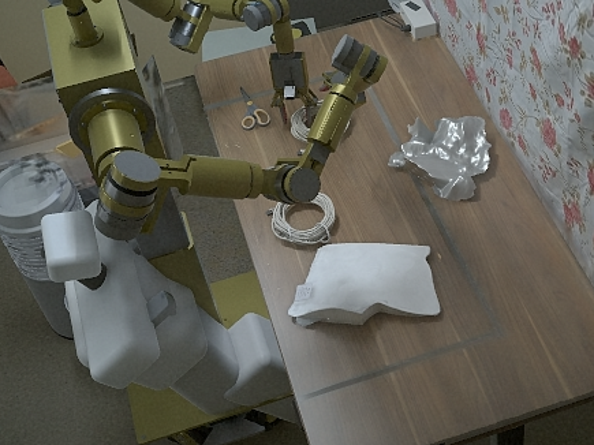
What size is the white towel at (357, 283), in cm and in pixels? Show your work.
True span ≈ 30.8 cm
Endpoints: (303, 285), (432, 282)
Span in pixels = √((432 - 303)² + (285 - 282)²) = 129 px
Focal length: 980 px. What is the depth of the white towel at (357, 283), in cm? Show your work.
Depth = focal length × true span / span in pixels = 980 × 30.8 / 129 = 234.0 cm
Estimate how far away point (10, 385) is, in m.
3.28
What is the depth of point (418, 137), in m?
2.63
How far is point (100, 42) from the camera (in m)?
2.07
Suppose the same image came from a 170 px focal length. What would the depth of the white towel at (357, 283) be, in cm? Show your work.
Depth = focal length × true span / span in pixels = 170 × 30.8 / 129 = 40.6 cm
